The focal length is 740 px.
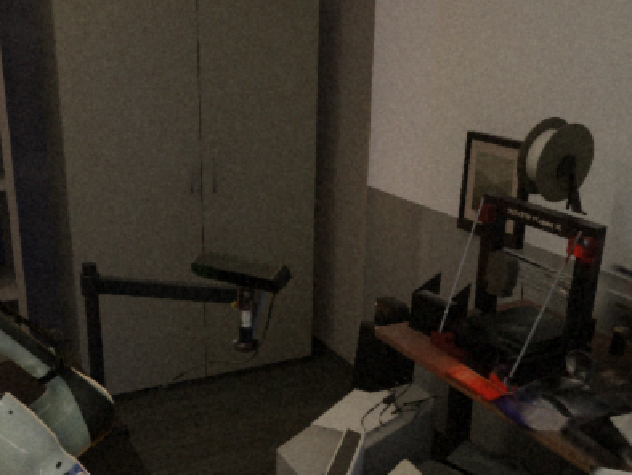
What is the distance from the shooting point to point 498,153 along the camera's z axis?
99.98 inches

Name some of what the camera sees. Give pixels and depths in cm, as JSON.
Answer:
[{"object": "filament printer", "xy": [542, 336], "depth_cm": 193.3}]

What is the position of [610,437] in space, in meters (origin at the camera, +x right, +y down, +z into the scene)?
(0.652, 0.442, 1.614)

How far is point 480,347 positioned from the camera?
1.954 meters

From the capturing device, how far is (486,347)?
1930 millimetres

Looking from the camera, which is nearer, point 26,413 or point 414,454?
point 26,413

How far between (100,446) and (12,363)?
18.76 inches

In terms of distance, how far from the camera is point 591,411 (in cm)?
174.3

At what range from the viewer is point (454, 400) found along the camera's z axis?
2.384 m

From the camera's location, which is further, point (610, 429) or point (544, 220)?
point (544, 220)

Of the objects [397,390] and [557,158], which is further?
[397,390]

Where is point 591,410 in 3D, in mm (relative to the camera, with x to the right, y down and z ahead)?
(659, 413, 1746)

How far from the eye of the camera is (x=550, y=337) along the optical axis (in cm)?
192.4

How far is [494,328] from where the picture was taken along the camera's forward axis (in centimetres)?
197.8

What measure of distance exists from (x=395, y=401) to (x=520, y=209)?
0.802 meters

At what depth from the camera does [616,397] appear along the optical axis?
5.969 feet

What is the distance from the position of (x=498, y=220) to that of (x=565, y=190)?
209 mm

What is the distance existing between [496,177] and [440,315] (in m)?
0.676
